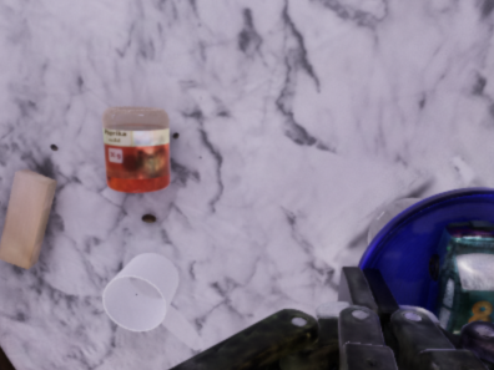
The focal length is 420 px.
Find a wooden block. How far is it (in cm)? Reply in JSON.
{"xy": [19, 244], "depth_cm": 33.2}
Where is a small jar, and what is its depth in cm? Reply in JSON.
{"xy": [127, 136], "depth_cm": 27.2}
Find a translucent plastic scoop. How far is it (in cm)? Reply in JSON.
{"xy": [134, 308], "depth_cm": 34.1}
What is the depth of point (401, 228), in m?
0.16
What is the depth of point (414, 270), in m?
0.17
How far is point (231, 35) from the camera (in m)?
0.29
